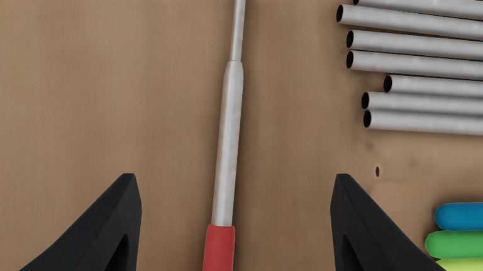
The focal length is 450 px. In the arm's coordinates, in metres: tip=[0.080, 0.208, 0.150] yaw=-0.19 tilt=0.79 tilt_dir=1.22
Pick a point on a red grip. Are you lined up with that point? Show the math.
Red grip: pixel (223, 256)
Going straight down, the gripper lands at: (206, 177)
Error right in the image ≈ 0.007 m
Error up in the image ≈ -0.034 m
Image right, in the arm's axes = (cos(yaw), sin(yaw)) = (cos(-0.19), sin(-0.19)) = (0.982, -0.189)
Image up, in the arm's axes = (-sin(yaw), cos(yaw)) = (0.189, 0.982)
Move = error right × image right + error up × image up = 0.007 × (0.982, -0.189) + (-0.034) × (0.189, 0.982) = (0.000, -0.035) m
Target = tip + move = (0.080, 0.208) + (0.000, -0.035) = (0.080, 0.173) m
Length of the move = √(0.000² + (-0.035)²) = 0.035 m
Lined up (within 0.02 m)? 0.035 ≥ 0.02, so no
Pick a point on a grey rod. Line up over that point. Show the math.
Grey rod: pixel (222, 207)
Going straight down, the gripper lands at: (206, 177)
Error right in the image ≈ 0.007 m
Error up in the image ≈ -0.013 m
Image right, in the arm's axes = (cos(yaw), sin(yaw)) = (cos(-0.19), sin(-0.19)) = (0.982, -0.189)
Image up, in the arm's axes = (-sin(yaw), cos(yaw)) = (0.189, 0.982)
Move = error right × image right + error up × image up = 0.007 × (0.982, -0.189) + (-0.013) × (0.189, 0.982) = (0.004, -0.014) m
Target = tip + move = (0.080, 0.208) + (0.004, -0.014) = (0.084, 0.194) m
Length of the move = √(0.004² + (-0.014)²) = 0.015 m
Lined up to begin with (within 0.02 m)? 0.015 < 0.02, so yes
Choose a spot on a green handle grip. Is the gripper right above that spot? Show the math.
Green handle grip: pixel (449, 248)
Going straight down, the gripper lands at: (206, 177)
Error right in the image ≈ 0.114 m
Error up in the image ≈ -0.034 m
Image right, in the arm's axes = (cos(yaw), sin(yaw)) = (cos(-0.19), sin(-0.19)) = (0.982, -0.189)
Image up, in the arm's axes = (-sin(yaw), cos(yaw)) = (0.189, 0.982)
Move = error right × image right + error up × image up = 0.114 × (0.982, -0.189) + (-0.034) × (0.189, 0.982) = (0.106, -0.055) m
Target = tip + move = (0.080, 0.208) + (0.106, -0.055) = (0.186, 0.153) m
Length of the move = √(0.106² + (-0.055)²) = 0.119 m
Lined up (within 0.02 m)? 0.119 ≥ 0.02, so no
